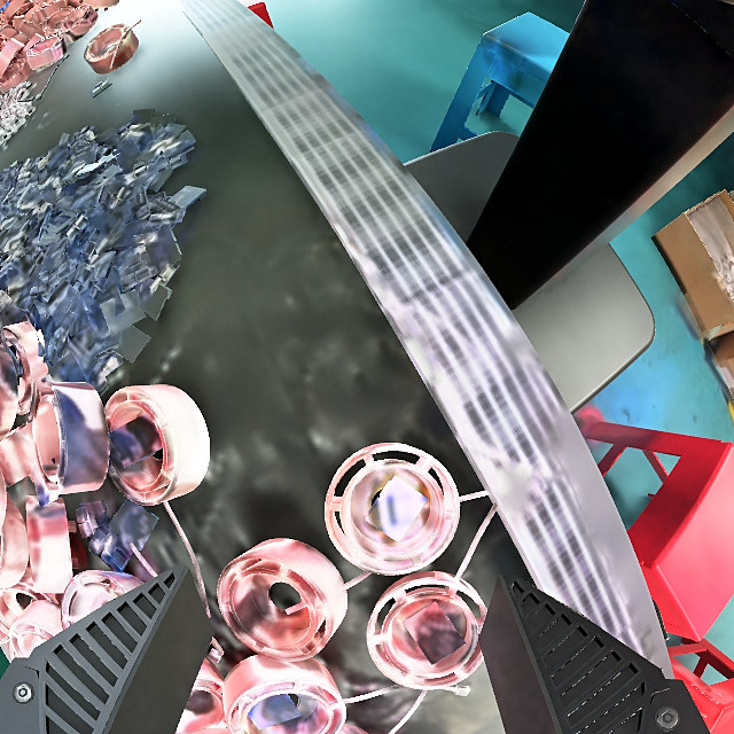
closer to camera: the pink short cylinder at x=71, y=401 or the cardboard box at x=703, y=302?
the pink short cylinder
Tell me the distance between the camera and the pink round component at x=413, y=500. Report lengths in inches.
5.9 inches
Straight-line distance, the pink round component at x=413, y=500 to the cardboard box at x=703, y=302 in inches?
53.5 inches
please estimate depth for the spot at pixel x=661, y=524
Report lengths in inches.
17.9 inches
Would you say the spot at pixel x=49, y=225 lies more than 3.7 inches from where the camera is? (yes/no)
yes
